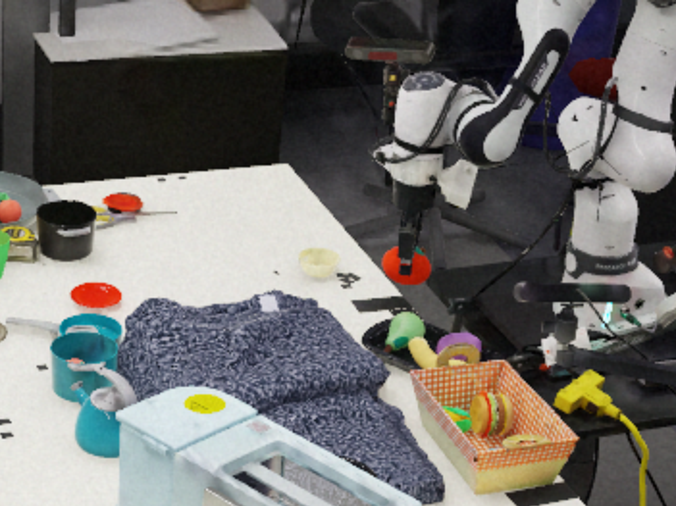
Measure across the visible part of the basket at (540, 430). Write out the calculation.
Real size: about 18.9 cm
Edges: (445, 455), (531, 387)
Size in pixels = sqrt((531 - 445)^2 + (455 - 387)^2) = 110 px
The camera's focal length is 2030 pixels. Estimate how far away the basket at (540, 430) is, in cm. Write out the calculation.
Distance from the camera = focal length * real size / size in pixels = 2030 * 18.9 / 110 = 348.8 cm
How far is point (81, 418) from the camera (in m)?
3.28
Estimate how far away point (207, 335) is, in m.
3.45
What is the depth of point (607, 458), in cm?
488.2
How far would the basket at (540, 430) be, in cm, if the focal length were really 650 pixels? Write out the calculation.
Distance from the camera = focal length * real size / size in pixels = 650 * 18.9 / 110 = 111.7 cm
